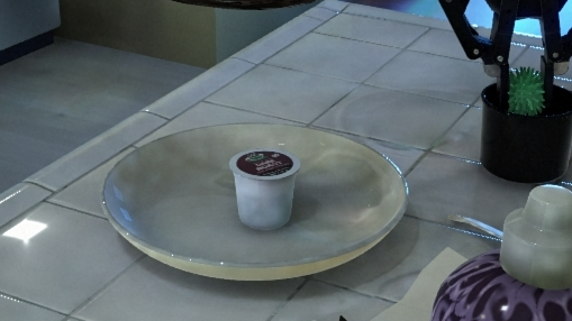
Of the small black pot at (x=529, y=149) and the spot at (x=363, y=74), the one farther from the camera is the spot at (x=363, y=74).
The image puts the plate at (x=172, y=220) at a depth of 0.766 metres.
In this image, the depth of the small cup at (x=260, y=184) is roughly 0.733 metres.
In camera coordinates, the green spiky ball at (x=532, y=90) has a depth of 0.825 metres.
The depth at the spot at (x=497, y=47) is 0.808 metres.
